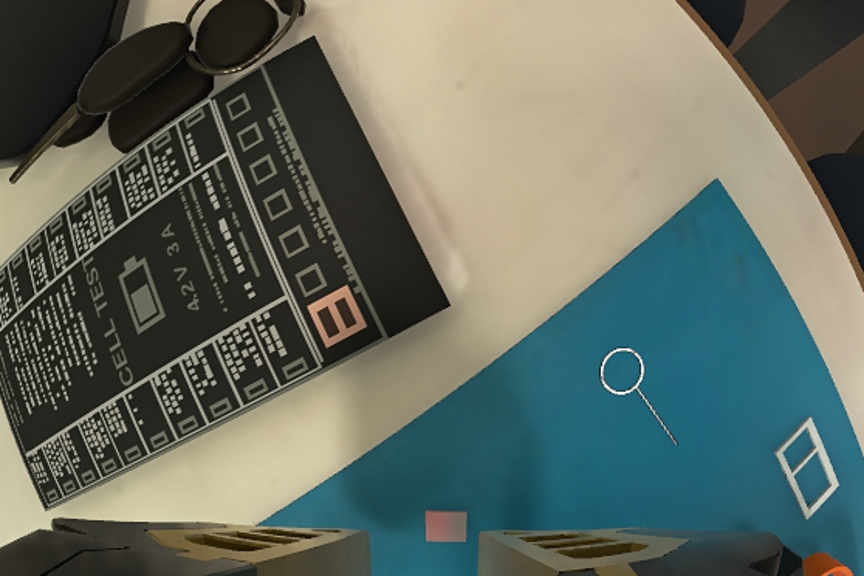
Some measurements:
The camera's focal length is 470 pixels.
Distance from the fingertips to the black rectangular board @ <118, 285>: 4 inches.
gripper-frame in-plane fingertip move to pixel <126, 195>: Left 3 inches; up 3 inches.
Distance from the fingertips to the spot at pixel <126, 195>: 5 inches.
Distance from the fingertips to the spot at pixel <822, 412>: 5 inches.
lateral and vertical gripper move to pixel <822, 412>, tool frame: Right 4 inches; up 1 inch.
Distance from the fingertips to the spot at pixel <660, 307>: 3 inches.
